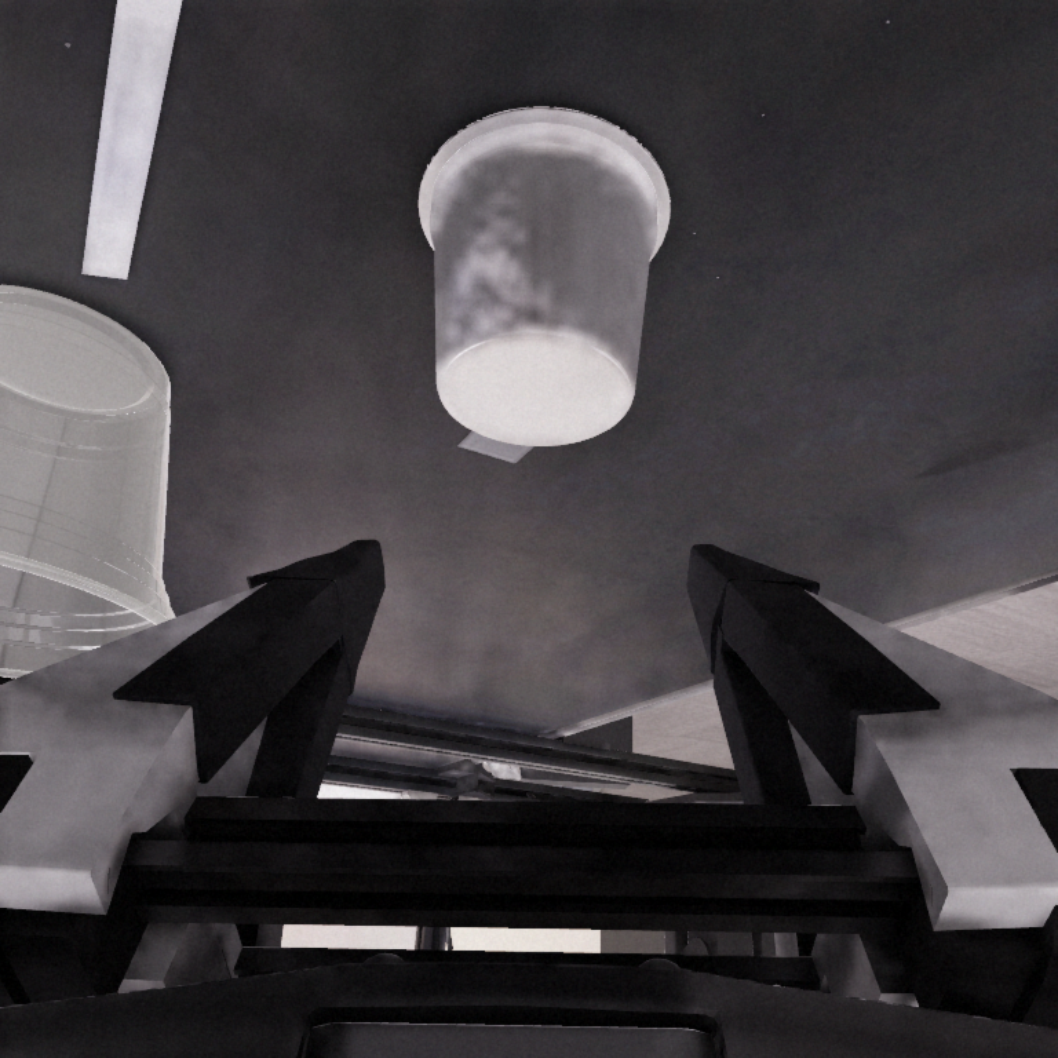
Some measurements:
The white coffee capsule measures 1.5 in across.
Measured along its longest side, the white coffee capsule is about 2.4 in.
In camera coordinates, the white coffee capsule has a depth of 5.6 in.
